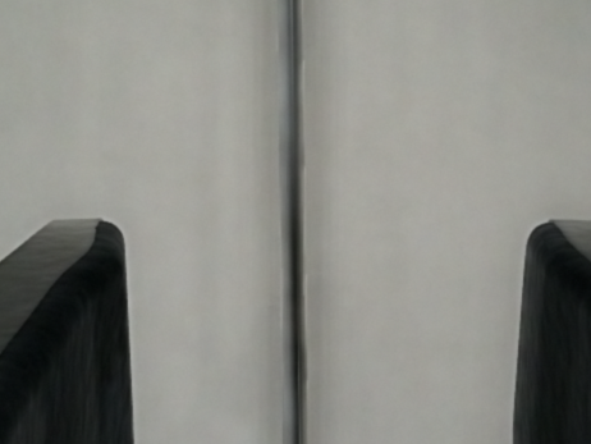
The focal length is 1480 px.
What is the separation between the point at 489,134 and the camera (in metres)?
0.163

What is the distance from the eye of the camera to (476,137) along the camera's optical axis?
163 mm

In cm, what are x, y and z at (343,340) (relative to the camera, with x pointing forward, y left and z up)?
(16.7, -0.5, -1.3)

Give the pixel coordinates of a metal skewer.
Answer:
(294, 27)

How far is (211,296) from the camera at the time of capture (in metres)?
0.167

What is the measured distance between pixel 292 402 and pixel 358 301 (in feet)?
0.093

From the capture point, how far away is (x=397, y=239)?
6.50 inches

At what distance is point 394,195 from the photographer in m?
0.164

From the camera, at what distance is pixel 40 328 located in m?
0.089

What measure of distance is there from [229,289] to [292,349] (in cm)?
2.8

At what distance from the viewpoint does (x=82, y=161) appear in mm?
165

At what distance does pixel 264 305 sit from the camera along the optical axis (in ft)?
0.548

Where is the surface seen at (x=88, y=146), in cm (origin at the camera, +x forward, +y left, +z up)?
(16.5, 2.3, 0.8)
